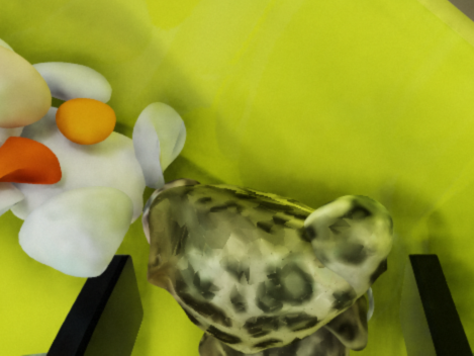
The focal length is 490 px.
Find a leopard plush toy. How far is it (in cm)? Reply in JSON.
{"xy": [264, 291], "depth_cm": 9.7}
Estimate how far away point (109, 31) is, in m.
0.108
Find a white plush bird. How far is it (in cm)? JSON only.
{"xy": [48, 150], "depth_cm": 9.8}
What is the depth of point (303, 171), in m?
0.123
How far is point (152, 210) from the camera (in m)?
0.106
